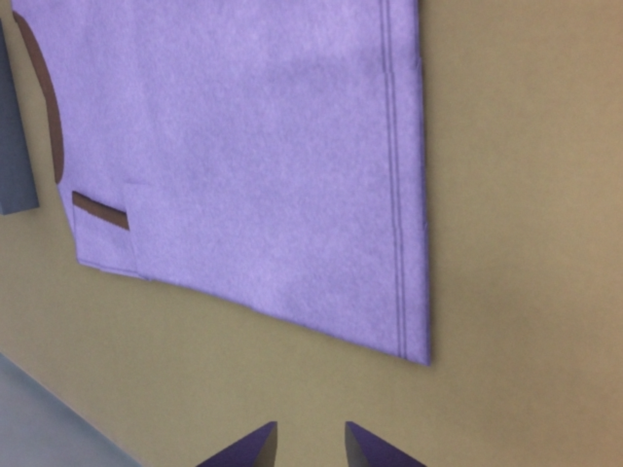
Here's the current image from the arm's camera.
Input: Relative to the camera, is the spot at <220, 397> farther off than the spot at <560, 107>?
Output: yep
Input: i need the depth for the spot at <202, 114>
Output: 36.0 centimeters
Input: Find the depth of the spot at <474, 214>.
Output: 25.7 centimeters
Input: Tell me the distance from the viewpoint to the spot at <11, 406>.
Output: 75.8 centimeters
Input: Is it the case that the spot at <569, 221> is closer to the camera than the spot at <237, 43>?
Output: yep
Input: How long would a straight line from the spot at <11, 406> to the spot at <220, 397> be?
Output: 48.2 centimeters
